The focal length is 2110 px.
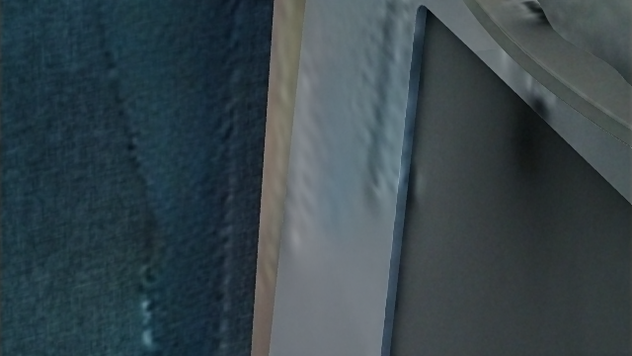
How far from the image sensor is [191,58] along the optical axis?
0.915 meters

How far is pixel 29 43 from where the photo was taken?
87.3 centimetres

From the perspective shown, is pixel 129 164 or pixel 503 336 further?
pixel 129 164

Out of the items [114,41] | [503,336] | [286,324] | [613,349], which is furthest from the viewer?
[114,41]

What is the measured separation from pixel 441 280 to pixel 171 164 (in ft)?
0.910

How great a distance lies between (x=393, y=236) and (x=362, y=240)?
2.4cm

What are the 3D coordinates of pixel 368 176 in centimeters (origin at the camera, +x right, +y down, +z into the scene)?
(1.8, -0.1, 70.7)

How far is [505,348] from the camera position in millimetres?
655

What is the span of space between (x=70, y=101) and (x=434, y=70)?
278mm

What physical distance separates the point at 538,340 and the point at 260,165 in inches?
13.53

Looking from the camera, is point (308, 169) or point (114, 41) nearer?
point (308, 169)

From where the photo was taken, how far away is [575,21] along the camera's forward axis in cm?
57.2

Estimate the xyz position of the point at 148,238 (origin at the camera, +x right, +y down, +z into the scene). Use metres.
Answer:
(-0.076, 0.027, 0.952)

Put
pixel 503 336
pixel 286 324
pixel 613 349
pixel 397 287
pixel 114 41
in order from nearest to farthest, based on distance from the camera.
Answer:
1. pixel 613 349
2. pixel 503 336
3. pixel 397 287
4. pixel 286 324
5. pixel 114 41

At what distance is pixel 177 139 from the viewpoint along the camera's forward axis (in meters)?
0.933

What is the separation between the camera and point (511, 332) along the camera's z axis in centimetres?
65.0

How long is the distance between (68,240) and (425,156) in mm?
296

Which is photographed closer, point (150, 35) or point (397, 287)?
point (397, 287)

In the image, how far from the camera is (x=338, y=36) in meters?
0.705

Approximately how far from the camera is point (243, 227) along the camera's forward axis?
97.5 cm

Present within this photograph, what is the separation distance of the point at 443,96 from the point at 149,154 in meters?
0.297

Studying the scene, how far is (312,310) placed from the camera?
77.5 centimetres

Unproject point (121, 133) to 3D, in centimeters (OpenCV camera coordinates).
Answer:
(-8.4, -2.0, 91.7)
